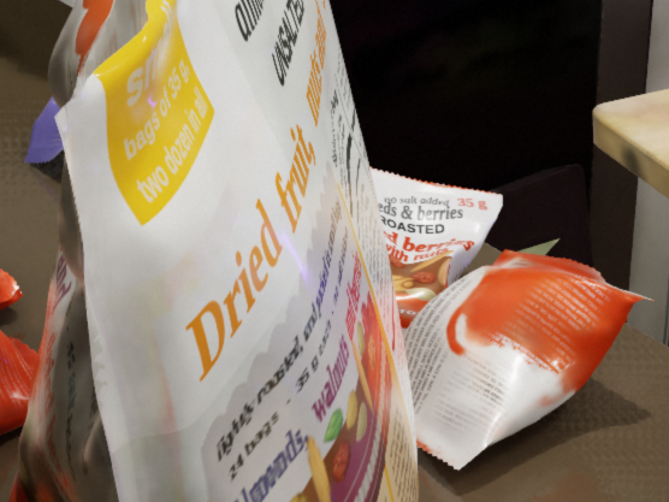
Which object lies further away from the lens, the snack pack seen at (x=461, y=354) or pixel (x=184, y=46)? Use a full sentence. Between the snack pack seen at (x=461, y=354) and pixel (x=184, y=46), the greater distance from the camera belongs to the snack pack seen at (x=461, y=354).
Estimate the distance from the camera to pixel (x=580, y=152). Use a full sentence. Measured from the camera, pixel (x=580, y=152) is 2035 millimetres away.
Which is the more faraway one, pixel (x=389, y=176) or pixel (x=524, y=54)? Use a full sentence. Given pixel (x=389, y=176) and pixel (x=524, y=54), the farther one from the lens is pixel (x=524, y=54).
Please tell me the depth of pixel (x=566, y=308) as seen from the camera. Use a full sentence. Pixel (x=566, y=308) has a depth from the camera of 792 millimetres.
How far off is pixel (x=22, y=297) from whoever took this picture? Use a full sentence. The z-distance from the camera to pixel (x=22, y=297) is 882 millimetres.
Calculate the distance from the snack pack seen at (x=461, y=354) to pixel (x=22, y=297). Use a full sentence. The segment joining the snack pack seen at (x=461, y=354) and pixel (x=22, y=297) has a length of 197 millimetres.
i need the depth for pixel (x=33, y=287)
Use a full sentence. Pixel (x=33, y=287) lies at roughly 890 millimetres from the camera.
Tell me how far it is between pixel (x=184, y=46) and pixel (x=389, y=176). Use a full sentence. Taking depth into account, pixel (x=184, y=46) and pixel (x=389, y=176) are 405 millimetres apart.
